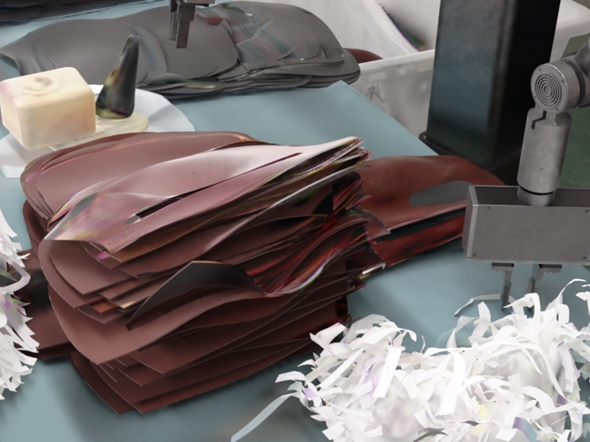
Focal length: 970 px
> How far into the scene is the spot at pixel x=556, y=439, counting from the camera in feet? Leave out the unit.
3.4
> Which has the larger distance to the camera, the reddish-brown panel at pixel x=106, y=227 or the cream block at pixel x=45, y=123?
cream block
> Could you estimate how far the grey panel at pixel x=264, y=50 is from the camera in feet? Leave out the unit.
5.9
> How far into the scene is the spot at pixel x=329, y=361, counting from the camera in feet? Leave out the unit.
3.4
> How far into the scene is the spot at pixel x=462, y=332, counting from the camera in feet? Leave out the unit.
3.9
